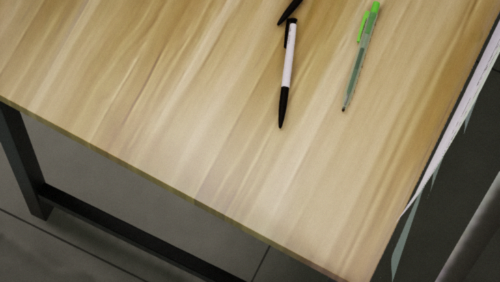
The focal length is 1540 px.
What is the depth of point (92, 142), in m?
1.827
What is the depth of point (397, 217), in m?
1.806
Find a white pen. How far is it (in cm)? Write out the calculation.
Pixel: (289, 47)
Opposite edges: (279, 128), (292, 17)
Apparent span = √((292 − 279)² + (128 − 17)²) = 112 px
Physical span ≈ 14.2 cm
Depth = focal length × physical span ÷ apparent span = 1540 × 14.2 ÷ 112 = 195.2 cm
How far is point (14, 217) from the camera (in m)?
2.561
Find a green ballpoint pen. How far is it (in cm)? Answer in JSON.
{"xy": [351, 79], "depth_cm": 184.7}
